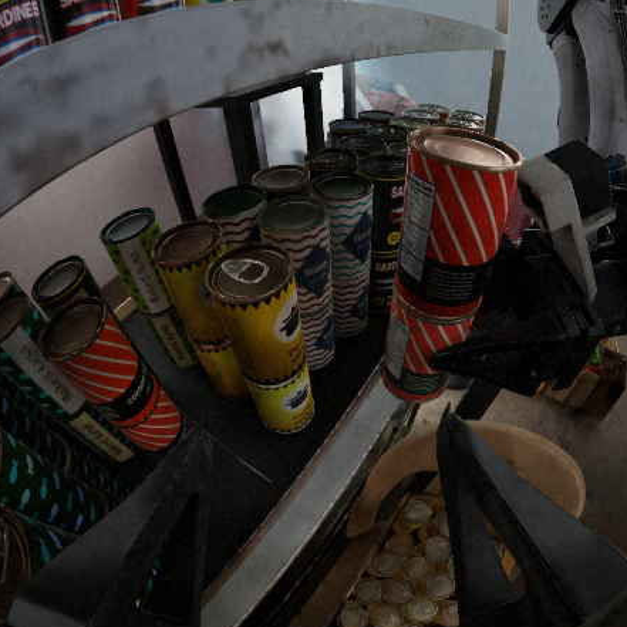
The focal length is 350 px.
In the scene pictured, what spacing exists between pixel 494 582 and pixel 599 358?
1.487m

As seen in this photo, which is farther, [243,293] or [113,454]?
[113,454]

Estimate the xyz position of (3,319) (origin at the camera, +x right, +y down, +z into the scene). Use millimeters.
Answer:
(-217, 3, 175)

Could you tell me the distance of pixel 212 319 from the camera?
0.836ft

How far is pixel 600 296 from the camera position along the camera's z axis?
0.558 feet

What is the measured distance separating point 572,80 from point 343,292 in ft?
1.120

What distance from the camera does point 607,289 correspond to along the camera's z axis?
6.68 inches

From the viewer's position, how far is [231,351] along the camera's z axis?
0.942 feet

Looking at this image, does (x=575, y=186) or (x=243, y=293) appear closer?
(x=575, y=186)

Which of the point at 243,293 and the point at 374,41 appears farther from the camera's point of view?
the point at 243,293

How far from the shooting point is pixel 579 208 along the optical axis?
5.20 inches

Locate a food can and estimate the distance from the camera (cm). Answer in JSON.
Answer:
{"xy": [381, 565], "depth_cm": 49.9}

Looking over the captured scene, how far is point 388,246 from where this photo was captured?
332mm

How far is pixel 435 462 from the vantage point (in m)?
0.509

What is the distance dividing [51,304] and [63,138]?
0.220 metres

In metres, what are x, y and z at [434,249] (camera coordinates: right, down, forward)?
(0.055, -0.029, 0.150)

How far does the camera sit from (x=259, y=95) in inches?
20.63

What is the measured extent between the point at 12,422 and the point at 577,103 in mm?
541

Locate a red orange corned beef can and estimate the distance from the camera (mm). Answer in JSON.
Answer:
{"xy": [94, 343], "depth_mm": 174}
